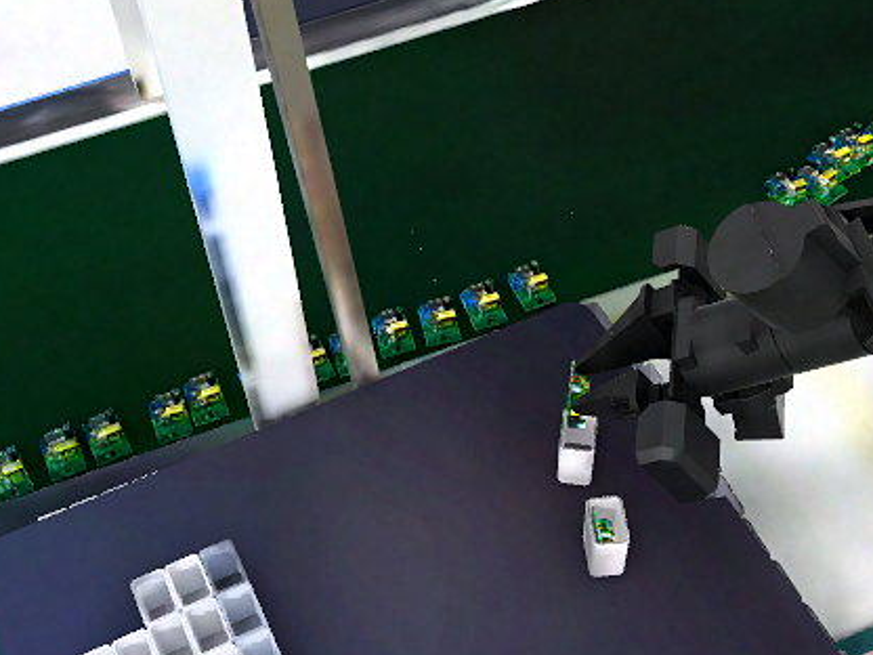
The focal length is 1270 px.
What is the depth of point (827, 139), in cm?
123.9
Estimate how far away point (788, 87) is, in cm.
128.7
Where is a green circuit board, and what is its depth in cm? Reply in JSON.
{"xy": [825, 187], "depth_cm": 118.6}
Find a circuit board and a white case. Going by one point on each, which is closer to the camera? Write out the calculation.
Circuit board: pixel (433, 320), depth ≈ 111.8 cm
White case: pixel (613, 561), depth ≈ 87.9 cm
Comparison: 87.9 < 111.8
Closer to the camera: white case
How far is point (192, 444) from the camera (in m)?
1.055
